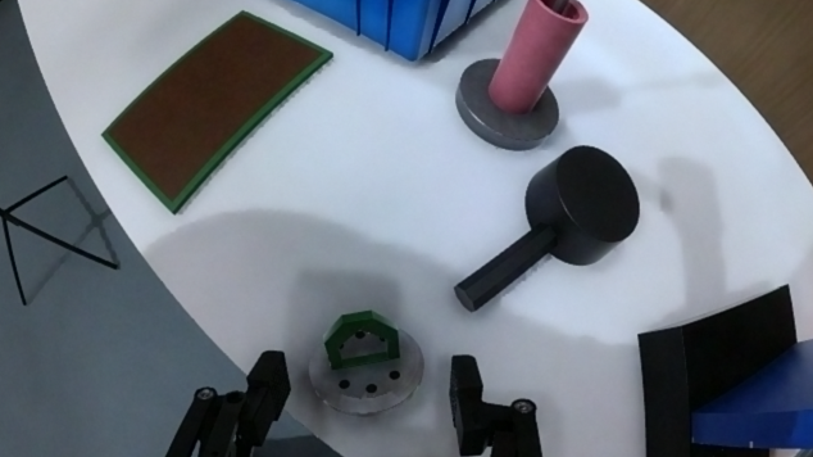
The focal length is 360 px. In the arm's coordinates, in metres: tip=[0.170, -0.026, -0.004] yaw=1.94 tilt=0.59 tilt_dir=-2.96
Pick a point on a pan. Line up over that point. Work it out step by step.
Pan: pixel (582, 229)
Where the gripper would land: (366, 380)
Error right in the picture ≈ 0.093 m
Error up in the picture ≈ 0.060 m
Picture right, in the arm's axes = (cos(yaw), sin(yaw)) = (cos(1.94), sin(1.94)) = (-0.361, 0.933)
Picture up, in the arm's axes = (-sin(yaw), cos(yaw)) = (-0.933, -0.361)
Move = error right × picture right + error up × picture up = 0.093 × (-0.361, 0.933) + 0.060 × (-0.933, -0.361) = (-0.090, 0.065) m
Goal = tip + move = (0.170, -0.026) + (-0.090, 0.065) = (0.080, 0.039) m
Distance to move = √((-0.090)² + 0.065²) = 0.111 m
Lined up to begin with (within 0.02 m)? 0.111 ≥ 0.02, so no
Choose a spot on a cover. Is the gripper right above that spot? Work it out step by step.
Cover: pixel (354, 357)
Where the gripper would land: (366, 380)
Error right in the picture ≈ -0.004 m
Error up in the picture ≈ 0.008 m
Picture right, in the arm's axes = (cos(yaw), sin(yaw)) = (cos(1.94), sin(1.94)) = (-0.361, 0.933)
Picture up, in the arm's axes = (-sin(yaw), cos(yaw)) = (-0.933, -0.361)
Move = error right × picture right + error up × picture up = -0.004 × (-0.361, 0.933) + 0.008 × (-0.933, -0.361) = (-0.006, -0.007) m
Goal = tip + move = (0.170, -0.026) + (-0.006, -0.007) = (0.164, -0.033) m
Distance to move = √((-0.006)² + (-0.007)²) = 0.009 m
Lined up (within 0.02 m)? 0.009 < 0.02, so yes
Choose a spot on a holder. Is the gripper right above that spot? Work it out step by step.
Holder: pixel (503, 112)
Where the gripper would land: (366, 380)
Error right in the picture ≈ 0.069 m
Error up in the picture ≈ 0.132 m
Picture right, in the arm's axes = (cos(yaw), sin(yaw)) = (cos(1.94), sin(1.94)) = (-0.361, 0.933)
Picture up, in the arm's axes = (-sin(yaw), cos(yaw)) = (-0.933, -0.361)
Move = error right × picture right + error up × picture up = 0.069 × (-0.361, 0.933) + 0.132 × (-0.933, -0.361) = (-0.148, 0.017) m
Goal = tip + move = (0.170, -0.026) + (-0.148, 0.017) = (0.022, -0.009) m
Distance to move = √((-0.148)² + 0.017²) = 0.149 m
Lined up (within 0.02 m)? 0.149 ≥ 0.02, so no
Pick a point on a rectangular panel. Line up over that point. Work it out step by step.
Rectangular panel: pixel (259, 76)
Where the gripper would land: (366, 380)
Error right in the picture ≈ -0.069 m
Error up in the picture ≈ 0.155 m
Picture right, in the arm's axes = (cos(yaw), sin(yaw)) = (cos(1.94), sin(1.94)) = (-0.361, 0.933)
Picture up, in the arm's axes = (-sin(yaw), cos(yaw)) = (-0.933, -0.361)
Move = error right × picture right + error up × picture up = -0.069 × (-0.361, 0.933) + 0.155 × (-0.933, -0.361) = (-0.120, -0.120) m
Goal = tip + move = (0.170, -0.026) + (-0.120, -0.120) = (0.050, -0.146) m
Distance to move = √((-0.120)² + (-0.120)²) = 0.170 m
Lined up to begin with (within 0.02 m)? 0.170 ≥ 0.02, so no
